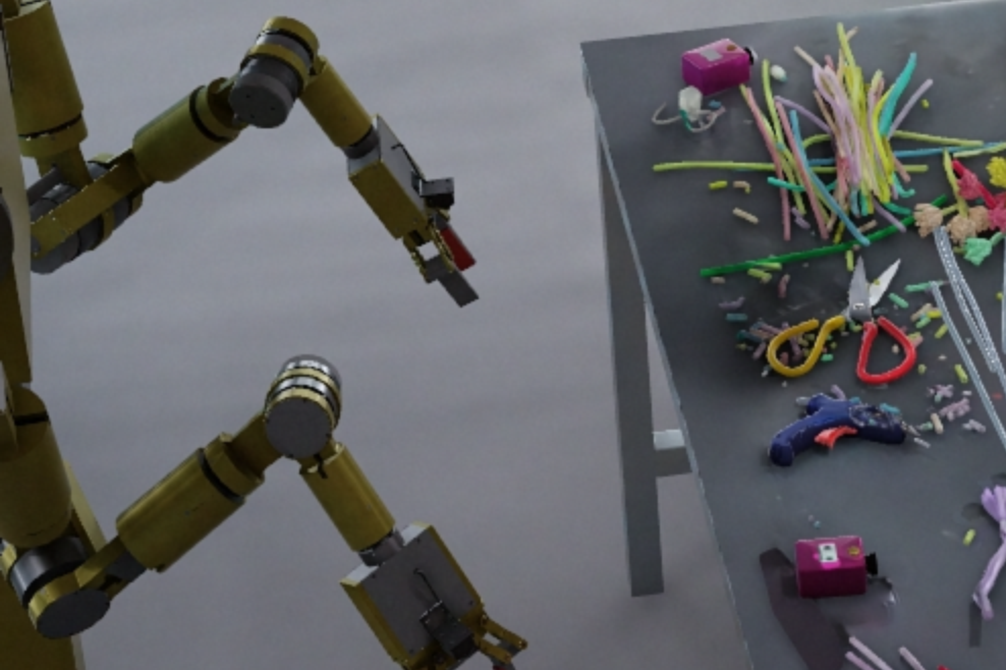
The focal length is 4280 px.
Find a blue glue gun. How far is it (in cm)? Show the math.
Location: (884, 426)
Opposite edges: (776, 434), (901, 416)
Size in the image = √((901 − 776)² + (434 − 416)²) = 126 px
Real size ≈ 12.8 cm
Distance from the camera = focal length × real size / size in the image = 4280 × 12.8 / 126 = 434.8 cm
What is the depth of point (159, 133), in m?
4.415
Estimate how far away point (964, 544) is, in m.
4.056
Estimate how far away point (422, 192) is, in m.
4.471
